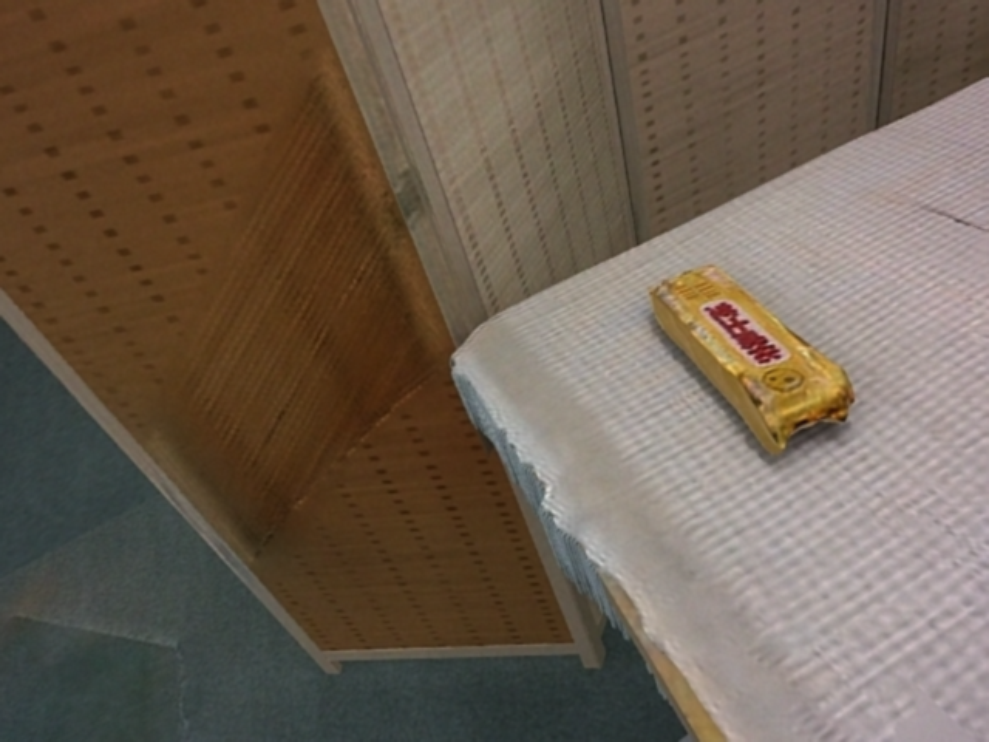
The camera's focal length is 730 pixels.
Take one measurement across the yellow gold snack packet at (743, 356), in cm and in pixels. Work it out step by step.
Physical span ≈ 6.4 cm
Endpoints: (713, 383), (782, 323)
Span in pixels = √((782 - 713)² + (383 - 323)²) = 91 px
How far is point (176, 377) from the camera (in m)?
0.833
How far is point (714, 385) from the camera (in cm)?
54.3
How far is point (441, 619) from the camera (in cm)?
114.3
